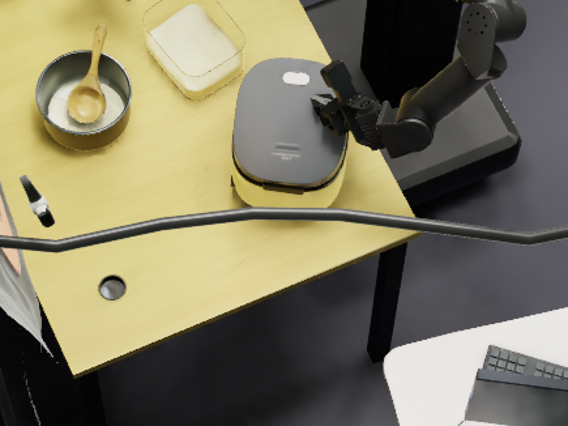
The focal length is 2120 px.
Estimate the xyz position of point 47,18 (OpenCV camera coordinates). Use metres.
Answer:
(-0.522, -0.429, 4.675)

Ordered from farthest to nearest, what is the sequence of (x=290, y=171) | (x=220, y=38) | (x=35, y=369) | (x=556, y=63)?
1. (x=556, y=63)
2. (x=35, y=369)
3. (x=220, y=38)
4. (x=290, y=171)

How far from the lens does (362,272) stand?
5.23 m

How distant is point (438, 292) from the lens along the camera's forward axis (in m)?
5.21

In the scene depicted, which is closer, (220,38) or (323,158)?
(323,158)

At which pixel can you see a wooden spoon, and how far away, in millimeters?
[81, 106], 4556 millimeters

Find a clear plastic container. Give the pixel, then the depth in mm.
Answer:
[186, 84], 4528 mm

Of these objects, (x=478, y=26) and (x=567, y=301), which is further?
(x=567, y=301)

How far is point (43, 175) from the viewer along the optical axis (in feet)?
14.79

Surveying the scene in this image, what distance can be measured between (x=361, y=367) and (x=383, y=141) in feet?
3.86

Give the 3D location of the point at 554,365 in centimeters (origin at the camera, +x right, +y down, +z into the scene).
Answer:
(54.9, 30.9, 430.9)

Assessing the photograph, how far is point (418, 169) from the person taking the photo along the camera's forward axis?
5.11 metres

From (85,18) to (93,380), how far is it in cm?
81.9

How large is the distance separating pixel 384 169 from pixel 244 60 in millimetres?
400

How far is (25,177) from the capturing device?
2.96 m

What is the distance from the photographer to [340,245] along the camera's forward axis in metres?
4.45

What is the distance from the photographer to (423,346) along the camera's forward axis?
14.227 ft

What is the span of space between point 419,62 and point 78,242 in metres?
2.15

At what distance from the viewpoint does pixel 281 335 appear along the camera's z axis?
16.906ft
